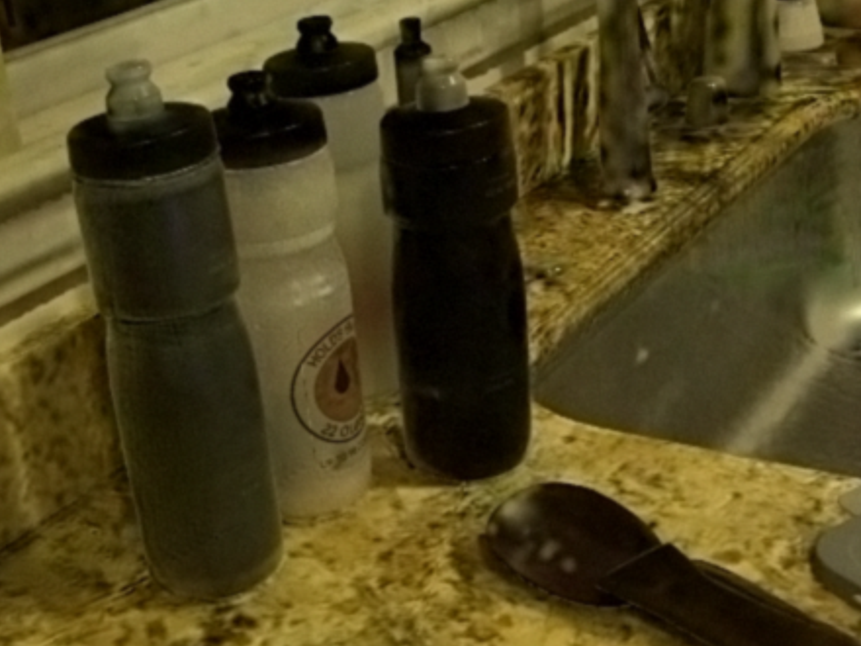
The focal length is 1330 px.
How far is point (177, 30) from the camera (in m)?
0.893
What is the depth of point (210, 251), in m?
0.595
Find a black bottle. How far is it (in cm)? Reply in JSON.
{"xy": [456, 408], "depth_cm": 71.2}
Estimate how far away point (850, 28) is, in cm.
151.4
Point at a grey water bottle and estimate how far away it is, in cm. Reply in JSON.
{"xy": [188, 549], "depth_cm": 65.1}
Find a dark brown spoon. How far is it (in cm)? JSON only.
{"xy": [593, 543], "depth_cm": 65.2}
